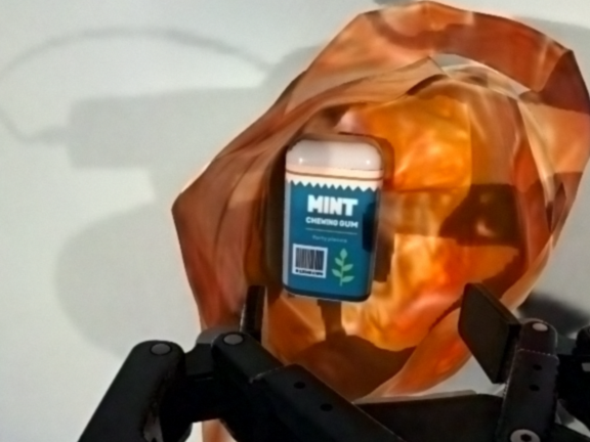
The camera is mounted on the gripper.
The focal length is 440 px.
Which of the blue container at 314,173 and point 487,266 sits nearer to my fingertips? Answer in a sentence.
Of the blue container at 314,173 and point 487,266, the one closer to the gripper's fingertips is the blue container at 314,173.

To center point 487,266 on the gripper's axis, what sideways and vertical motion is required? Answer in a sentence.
Aligning the claw with point 487,266 in the gripper's frame takes 0.100m right and 0.026m down.

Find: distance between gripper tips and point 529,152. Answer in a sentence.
The Euclidean distance from the gripper fingertips to point 529,152 is 0.139m.

